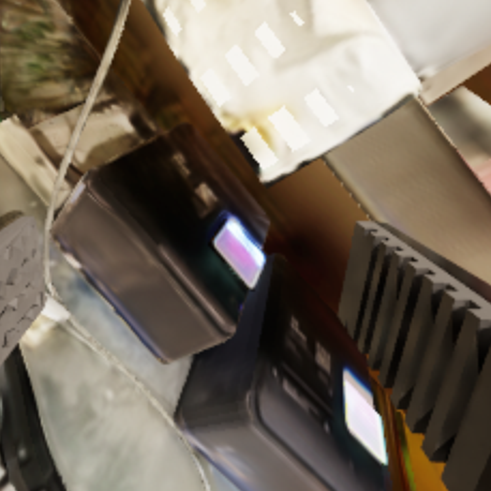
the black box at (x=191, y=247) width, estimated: 17.0 centimeters
